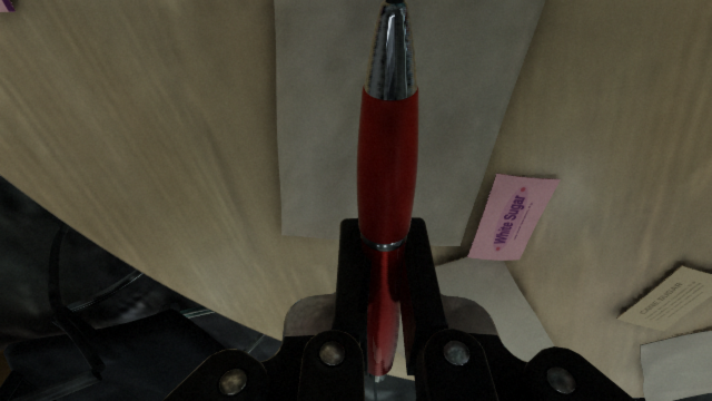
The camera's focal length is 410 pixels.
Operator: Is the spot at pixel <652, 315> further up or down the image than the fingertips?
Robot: Down.
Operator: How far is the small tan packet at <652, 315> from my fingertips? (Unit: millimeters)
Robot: About 271 mm.
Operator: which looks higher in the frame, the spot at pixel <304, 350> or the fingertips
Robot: The fingertips.
